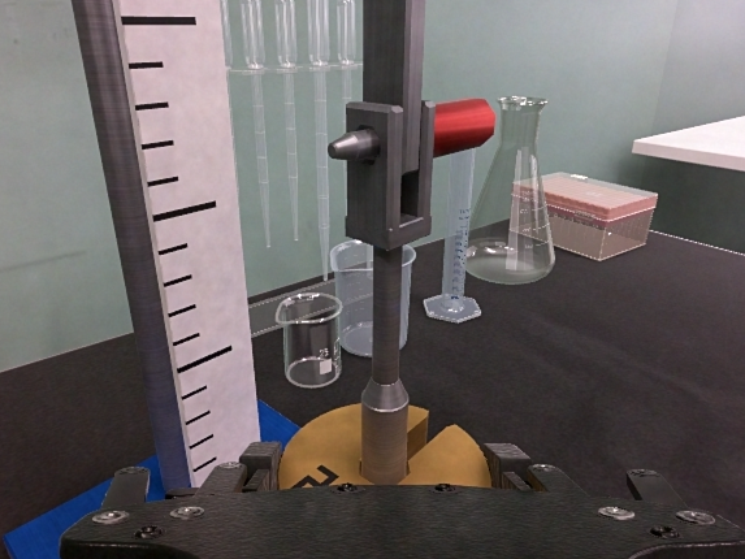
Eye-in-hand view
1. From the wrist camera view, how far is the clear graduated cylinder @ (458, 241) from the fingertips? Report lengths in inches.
approx. 11.1 in
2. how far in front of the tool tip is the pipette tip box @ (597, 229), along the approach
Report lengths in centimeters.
approx. 36.4 cm
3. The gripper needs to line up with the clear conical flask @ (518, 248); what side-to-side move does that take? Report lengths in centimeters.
12.4 cm right
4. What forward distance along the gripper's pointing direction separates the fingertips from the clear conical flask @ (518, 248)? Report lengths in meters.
approx. 0.308 m
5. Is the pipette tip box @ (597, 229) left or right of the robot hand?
right
